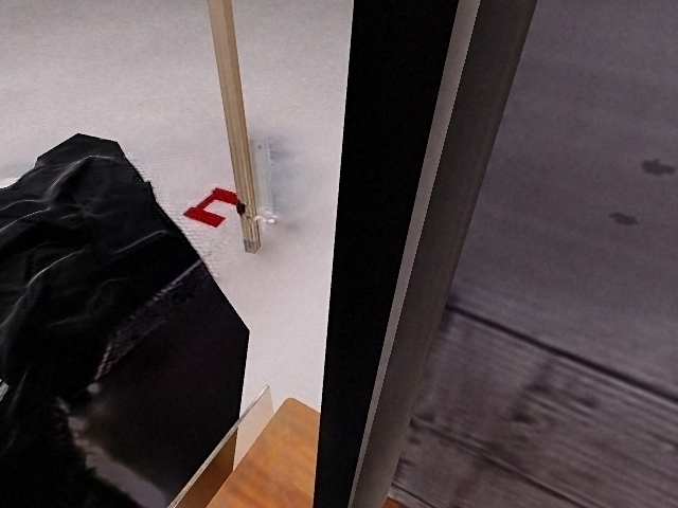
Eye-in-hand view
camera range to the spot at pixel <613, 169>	6.2 cm
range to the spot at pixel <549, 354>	8.8 cm
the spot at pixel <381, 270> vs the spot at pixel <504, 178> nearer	the spot at pixel <381, 270>
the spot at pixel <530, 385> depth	9.7 cm
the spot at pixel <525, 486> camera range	12.0 cm
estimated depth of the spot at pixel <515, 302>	8.5 cm
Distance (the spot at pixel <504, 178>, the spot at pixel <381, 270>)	4.5 cm
